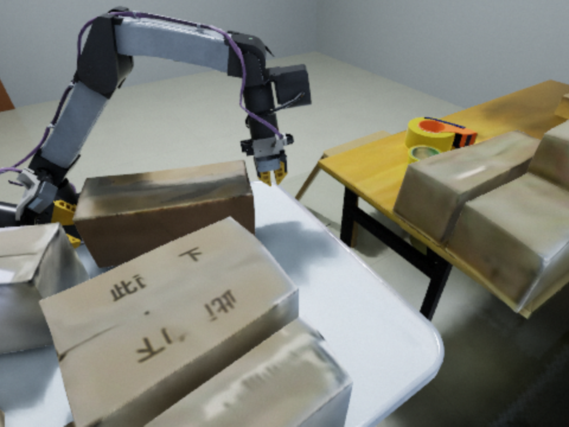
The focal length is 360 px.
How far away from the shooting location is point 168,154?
2.525 m

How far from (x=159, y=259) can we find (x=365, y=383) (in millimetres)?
335

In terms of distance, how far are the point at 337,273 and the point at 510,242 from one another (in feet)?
0.959

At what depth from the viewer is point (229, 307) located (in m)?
0.422

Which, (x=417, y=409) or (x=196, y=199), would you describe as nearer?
(x=196, y=199)

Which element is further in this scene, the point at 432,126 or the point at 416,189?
the point at 432,126

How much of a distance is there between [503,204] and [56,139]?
33.06 inches

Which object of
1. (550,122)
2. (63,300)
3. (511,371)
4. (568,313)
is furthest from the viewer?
(568,313)

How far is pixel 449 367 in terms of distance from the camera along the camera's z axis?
1255 mm

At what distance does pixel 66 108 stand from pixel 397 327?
69.8 centimetres

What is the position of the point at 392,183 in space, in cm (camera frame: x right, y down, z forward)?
(27.3, -7.6, 88.7)

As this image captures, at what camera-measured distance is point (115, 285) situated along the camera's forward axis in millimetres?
455

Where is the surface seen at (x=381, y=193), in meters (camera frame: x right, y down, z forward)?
(0.234, -0.047, 0.853)

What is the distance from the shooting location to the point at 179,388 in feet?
1.260

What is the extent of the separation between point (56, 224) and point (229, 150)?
203.0cm

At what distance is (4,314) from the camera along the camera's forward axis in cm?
51.3

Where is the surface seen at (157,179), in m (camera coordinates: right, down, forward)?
(-0.245, -0.065, 0.703)

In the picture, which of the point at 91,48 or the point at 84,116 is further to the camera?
the point at 84,116

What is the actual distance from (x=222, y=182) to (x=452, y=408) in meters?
1.069

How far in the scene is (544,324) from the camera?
137.2cm

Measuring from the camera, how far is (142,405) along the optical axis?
35.9 centimetres

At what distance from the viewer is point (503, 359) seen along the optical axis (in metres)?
1.266

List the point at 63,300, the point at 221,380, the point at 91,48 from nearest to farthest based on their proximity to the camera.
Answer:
the point at 221,380 → the point at 63,300 → the point at 91,48
